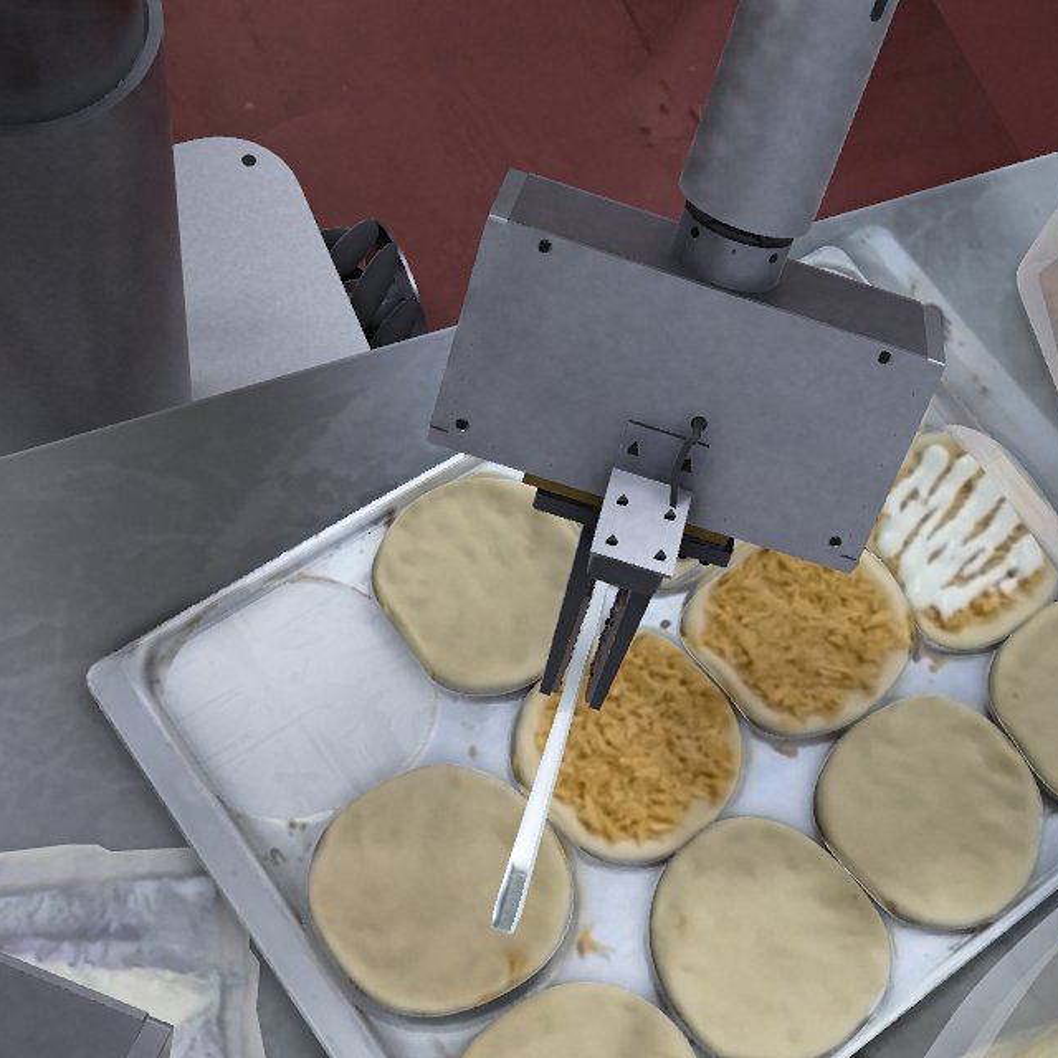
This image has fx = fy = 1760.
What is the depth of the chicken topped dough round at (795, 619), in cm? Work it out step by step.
True size: about 9.0 cm
Opposite edges: (742, 558), (871, 707)
Apparent size = sqrt((871 - 742)^2 + (707 - 558)^2) = 197 px
Distance from the camera = focal length * true size / apparent size = 1760 * 9.0 / 197 = 80.4 cm
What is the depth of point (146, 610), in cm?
75.6
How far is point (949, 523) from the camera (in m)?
0.849
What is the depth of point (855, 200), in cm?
205.1
